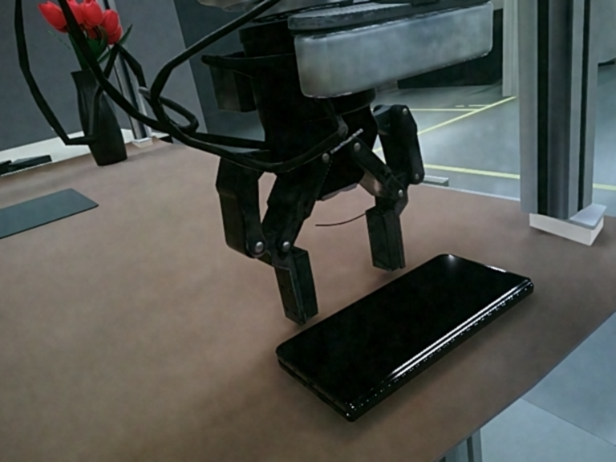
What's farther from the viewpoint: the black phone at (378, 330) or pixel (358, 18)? black phone at (378, 330)
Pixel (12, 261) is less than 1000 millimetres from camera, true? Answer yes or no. Yes
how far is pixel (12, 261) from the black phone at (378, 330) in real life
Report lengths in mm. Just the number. 485
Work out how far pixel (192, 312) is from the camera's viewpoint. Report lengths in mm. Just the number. 378
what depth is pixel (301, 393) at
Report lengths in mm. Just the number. 269
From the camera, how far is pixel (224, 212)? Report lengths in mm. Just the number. 288
